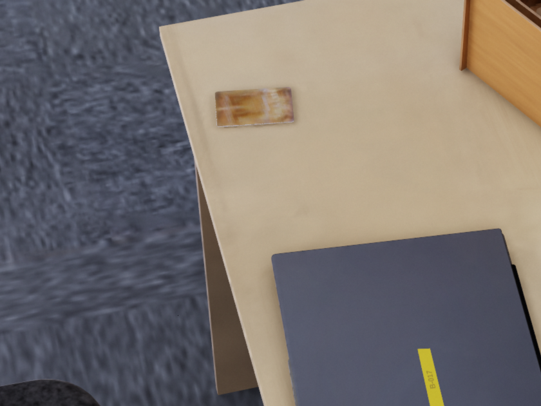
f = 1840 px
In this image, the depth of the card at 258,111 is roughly 6.7 feet.
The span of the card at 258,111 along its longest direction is 0.3 feet.
